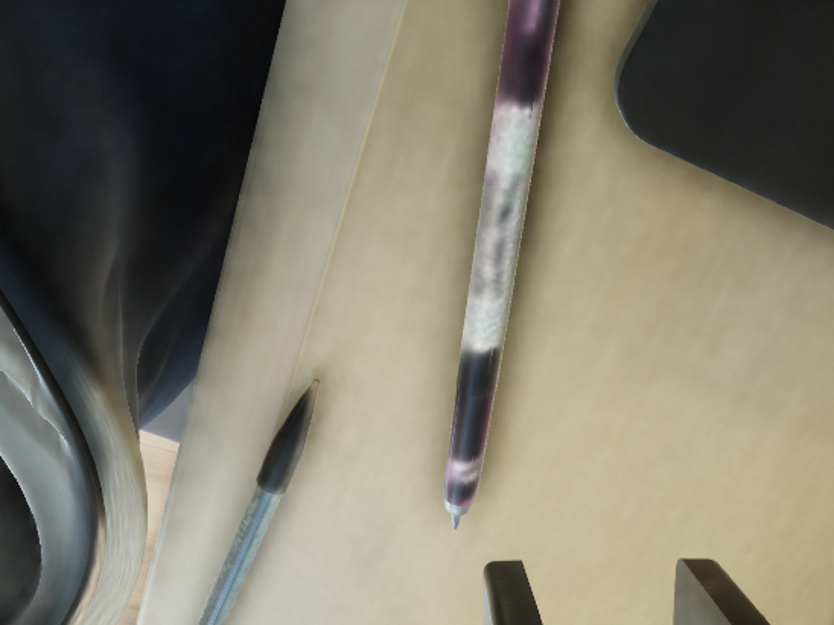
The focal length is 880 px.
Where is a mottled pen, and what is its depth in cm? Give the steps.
Pixel: (521, 114)
Edge pixels: (473, 259), (517, 266)
Size in the image = √((517 − 473)² + (266 − 259)²) = 45 px
Real size ≈ 1.0 cm
Distance = focal length × real size ÷ size in the image = 880 × 1.0 ÷ 45 = 19.6 cm
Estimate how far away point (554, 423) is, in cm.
23.9
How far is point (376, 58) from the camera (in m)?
0.20
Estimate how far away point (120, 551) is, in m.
0.17
